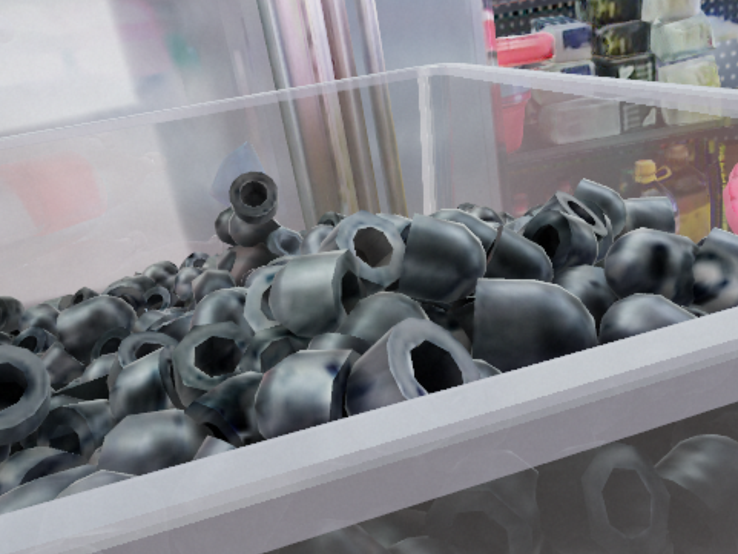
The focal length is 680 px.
i need the depth for the spot at pixel column 154, row 422
a. 0.18 m
b. 0.05 m
c. 0.09 m
d. 0.02 m
c
What is the distance between the camera and the spot at pixel column 645, row 301?
a. 0.22 m
b. 0.14 m
c. 0.09 m
c
Judging from the image, how far is the spot at pixel column 645, row 301 from the spot at pixel column 226, row 313?
a. 0.12 m
b. 0.03 m
c. 0.07 m
d. 0.04 m
c
what is distance of the spot at pixel column 510, row 235 to the camera
a. 0.01 m
b. 0.05 m
c. 0.12 m
d. 0.03 m
c
From where this photo was taken, how far away is the spot at pixel column 226, row 313?
a. 0.18 m
b. 0.13 m
b
Give me the depth of the spot at pixel column 258, row 298.
a. 0.06 m
b. 0.16 m
c. 0.08 m
d. 0.11 m
d
Depth reading at the spot at pixel column 507, row 349?
a. 0.09 m
b. 0.05 m
a
